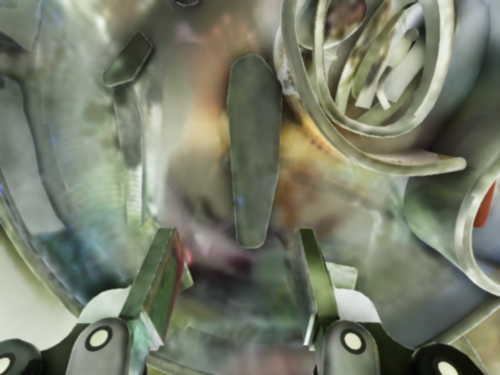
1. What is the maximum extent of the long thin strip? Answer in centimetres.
7.9 centimeters
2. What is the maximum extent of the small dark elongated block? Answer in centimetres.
3.2 centimeters
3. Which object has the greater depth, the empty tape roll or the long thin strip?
The long thin strip
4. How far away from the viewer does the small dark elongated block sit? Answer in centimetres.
12.9 centimeters
